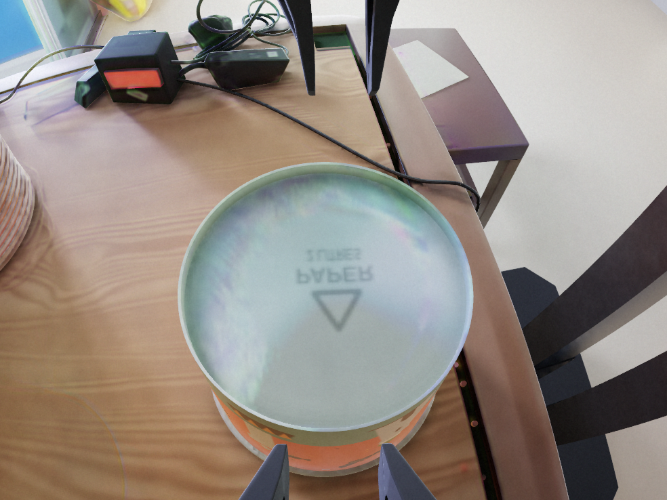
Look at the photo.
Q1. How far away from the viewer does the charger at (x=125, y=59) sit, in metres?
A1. 0.380 metres

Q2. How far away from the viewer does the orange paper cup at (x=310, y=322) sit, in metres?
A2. 0.181 metres

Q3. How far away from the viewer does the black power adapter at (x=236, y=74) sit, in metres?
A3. 0.429 metres

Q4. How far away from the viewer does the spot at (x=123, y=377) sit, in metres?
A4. 0.287 metres

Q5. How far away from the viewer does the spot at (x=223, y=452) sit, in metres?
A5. 0.265 metres

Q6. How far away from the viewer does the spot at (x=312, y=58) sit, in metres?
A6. 0.173 metres

